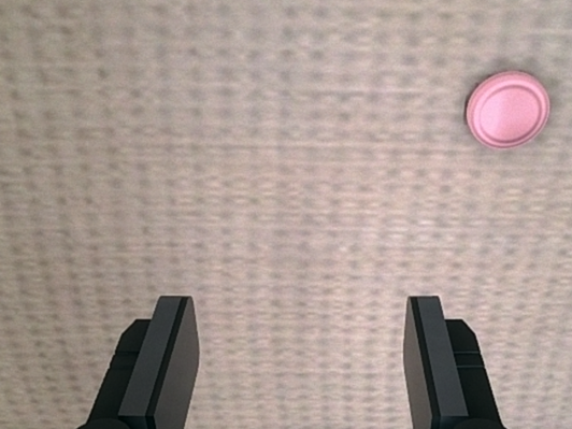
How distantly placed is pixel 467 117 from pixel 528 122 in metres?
0.02

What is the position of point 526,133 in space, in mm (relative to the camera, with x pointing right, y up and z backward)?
(94, 31, -257)

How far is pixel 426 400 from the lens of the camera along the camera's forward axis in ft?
0.42

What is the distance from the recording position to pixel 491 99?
250mm

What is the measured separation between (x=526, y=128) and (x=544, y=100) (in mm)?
13

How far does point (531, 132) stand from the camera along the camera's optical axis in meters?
0.26

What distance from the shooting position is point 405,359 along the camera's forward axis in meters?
0.16

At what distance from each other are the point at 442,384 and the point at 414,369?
0.02m

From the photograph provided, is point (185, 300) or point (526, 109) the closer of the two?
point (185, 300)

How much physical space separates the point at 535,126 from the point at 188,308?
16.7cm

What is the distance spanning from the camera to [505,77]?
0.25m

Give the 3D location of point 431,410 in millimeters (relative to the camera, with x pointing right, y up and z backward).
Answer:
(27, -36, -121)

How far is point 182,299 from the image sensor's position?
5.96 inches

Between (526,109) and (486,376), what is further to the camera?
(526,109)

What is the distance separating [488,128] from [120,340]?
0.17m

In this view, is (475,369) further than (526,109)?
No

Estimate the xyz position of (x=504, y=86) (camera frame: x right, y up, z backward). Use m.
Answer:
(0.082, 0.048, -0.247)

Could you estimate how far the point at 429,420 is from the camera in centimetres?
12.3

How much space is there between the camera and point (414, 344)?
0.466ft

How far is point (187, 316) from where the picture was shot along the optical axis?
0.496 feet

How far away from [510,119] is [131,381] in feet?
0.60
